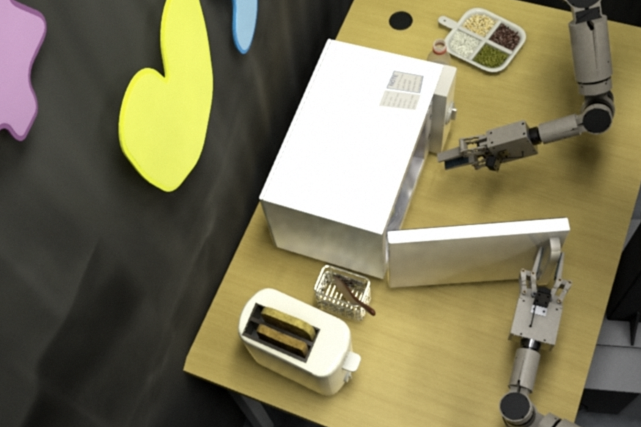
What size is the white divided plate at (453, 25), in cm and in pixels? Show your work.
Real size ≈ 21.5 cm
Edge pixels: (439, 17), (515, 54)
Size in pixels = √((515 − 439)² + (54 − 17)²) = 85 px
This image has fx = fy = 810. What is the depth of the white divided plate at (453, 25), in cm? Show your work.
Distance from the camera = focal length × real size ÷ size in pixels = 810 × 21.5 ÷ 85 = 204.9 cm
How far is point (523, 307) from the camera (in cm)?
152.7
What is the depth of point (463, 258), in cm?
163.5
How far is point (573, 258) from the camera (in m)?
1.760
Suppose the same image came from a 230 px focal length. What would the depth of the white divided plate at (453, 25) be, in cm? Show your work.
Distance from the camera = focal length × real size ÷ size in pixels = 230 × 21.5 ÷ 85 = 58.2 cm
